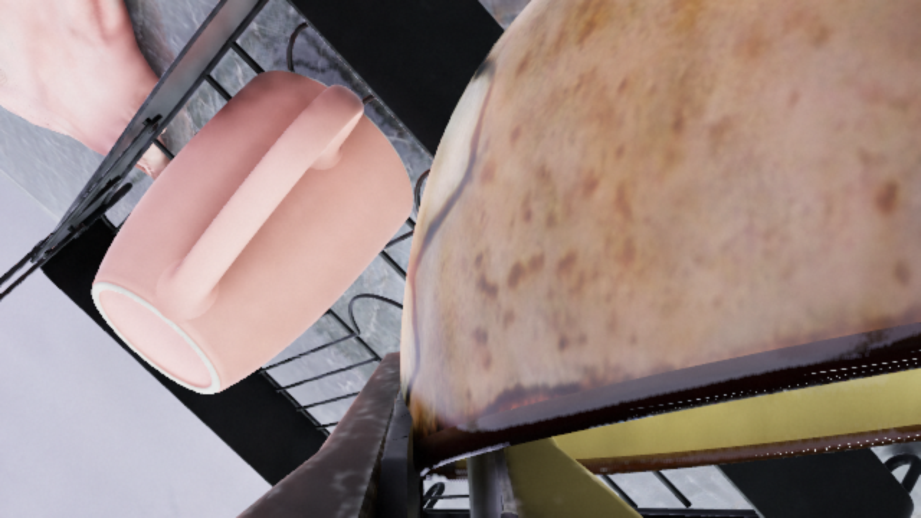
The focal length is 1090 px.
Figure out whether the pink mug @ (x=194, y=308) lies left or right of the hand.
Left for the pink mug.

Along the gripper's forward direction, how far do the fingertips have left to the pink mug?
Still 131 millimetres.

